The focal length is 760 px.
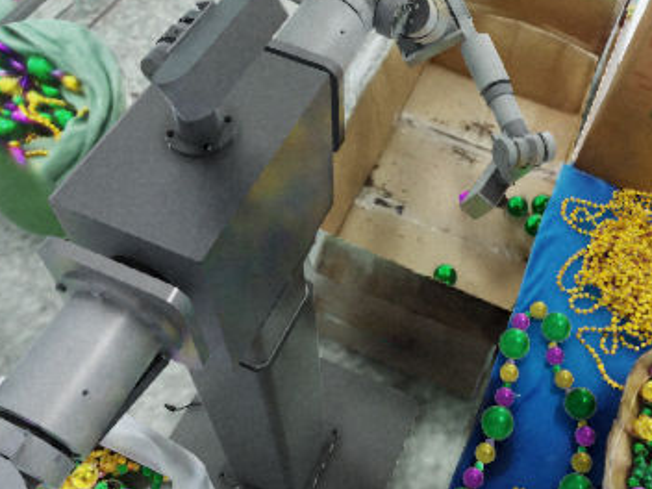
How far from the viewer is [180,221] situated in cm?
74.8

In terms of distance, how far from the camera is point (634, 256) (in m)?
1.309

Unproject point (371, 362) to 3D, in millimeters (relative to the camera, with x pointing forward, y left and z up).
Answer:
(1888, -115, -285)

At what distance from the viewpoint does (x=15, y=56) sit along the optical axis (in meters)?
1.841

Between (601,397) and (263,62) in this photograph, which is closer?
(263,62)

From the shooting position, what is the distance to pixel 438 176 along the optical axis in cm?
168.9

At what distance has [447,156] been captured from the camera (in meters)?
1.719

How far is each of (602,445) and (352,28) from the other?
0.737 meters

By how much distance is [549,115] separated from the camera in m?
1.776

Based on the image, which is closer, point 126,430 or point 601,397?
point 126,430

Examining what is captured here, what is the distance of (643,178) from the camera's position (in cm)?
136.6

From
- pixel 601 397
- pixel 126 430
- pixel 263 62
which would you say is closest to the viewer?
pixel 263 62

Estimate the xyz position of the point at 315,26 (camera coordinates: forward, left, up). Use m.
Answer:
(0.959, 0.013, 0.279)

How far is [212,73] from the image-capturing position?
634 millimetres

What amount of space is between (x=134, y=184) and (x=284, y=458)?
79.6 centimetres

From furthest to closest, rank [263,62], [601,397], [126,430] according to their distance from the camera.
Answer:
[601,397] → [126,430] → [263,62]

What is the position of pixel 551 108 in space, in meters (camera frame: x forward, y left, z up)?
(1.788, -0.550, 0.332)

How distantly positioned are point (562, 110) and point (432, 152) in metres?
0.355

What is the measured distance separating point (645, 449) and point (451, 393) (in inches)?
30.38

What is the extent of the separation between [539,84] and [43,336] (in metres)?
1.372

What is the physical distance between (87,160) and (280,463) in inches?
32.78

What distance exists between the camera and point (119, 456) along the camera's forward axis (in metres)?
1.082
